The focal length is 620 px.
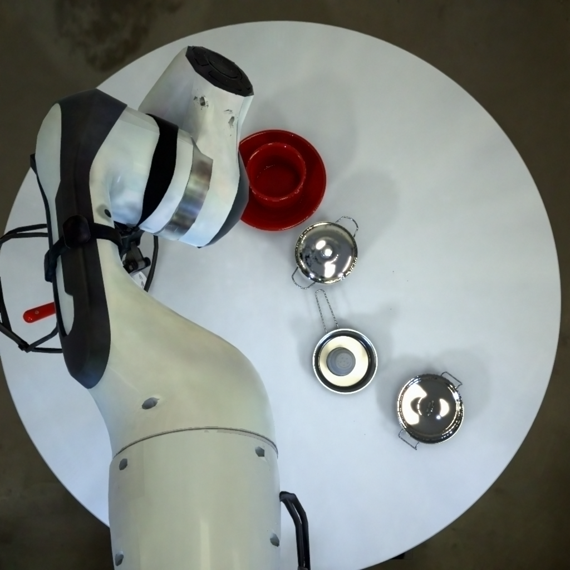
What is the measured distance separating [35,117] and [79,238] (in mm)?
1591

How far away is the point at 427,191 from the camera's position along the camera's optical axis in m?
1.024

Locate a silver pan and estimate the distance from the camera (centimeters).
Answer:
[352,385], 98.2 centimeters

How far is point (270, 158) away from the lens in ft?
3.291

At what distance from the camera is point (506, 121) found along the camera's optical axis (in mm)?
1801

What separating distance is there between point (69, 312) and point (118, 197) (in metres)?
0.122

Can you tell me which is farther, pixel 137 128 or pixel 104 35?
pixel 104 35

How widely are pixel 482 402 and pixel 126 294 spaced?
71.8 cm

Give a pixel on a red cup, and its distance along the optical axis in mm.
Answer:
(270, 175), 1025 mm

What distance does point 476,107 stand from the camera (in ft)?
3.419

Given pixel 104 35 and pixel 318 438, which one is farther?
pixel 104 35

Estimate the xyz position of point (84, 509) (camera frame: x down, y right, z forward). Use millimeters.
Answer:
(603, -537, 1676)

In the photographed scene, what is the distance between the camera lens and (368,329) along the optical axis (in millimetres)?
995

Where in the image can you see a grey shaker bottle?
[343,357]

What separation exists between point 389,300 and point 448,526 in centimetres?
93.5

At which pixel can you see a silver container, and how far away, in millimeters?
(436, 441), 934 millimeters

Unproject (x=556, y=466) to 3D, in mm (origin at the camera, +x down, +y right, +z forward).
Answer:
(484, 725, 1668)

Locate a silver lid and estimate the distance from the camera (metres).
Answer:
[332, 250], 0.928 metres

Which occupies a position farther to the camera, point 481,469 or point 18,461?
point 18,461

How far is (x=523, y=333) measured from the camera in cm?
99.0

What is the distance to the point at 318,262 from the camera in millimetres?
934

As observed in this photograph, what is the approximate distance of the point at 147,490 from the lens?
358mm
